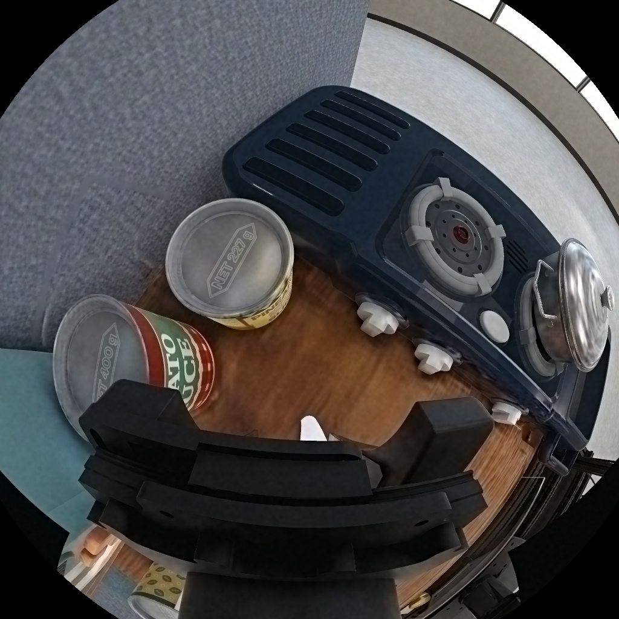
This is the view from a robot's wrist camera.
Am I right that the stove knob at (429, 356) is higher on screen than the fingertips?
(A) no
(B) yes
B

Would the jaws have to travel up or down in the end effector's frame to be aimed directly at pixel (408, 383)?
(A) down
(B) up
B

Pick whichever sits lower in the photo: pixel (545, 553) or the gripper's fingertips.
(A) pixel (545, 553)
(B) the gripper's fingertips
A

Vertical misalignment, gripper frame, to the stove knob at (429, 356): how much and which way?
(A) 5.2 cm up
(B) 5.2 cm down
A

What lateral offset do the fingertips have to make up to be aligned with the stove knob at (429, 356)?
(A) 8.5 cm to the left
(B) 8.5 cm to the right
B

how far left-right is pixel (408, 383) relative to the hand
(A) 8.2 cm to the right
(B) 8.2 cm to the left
A

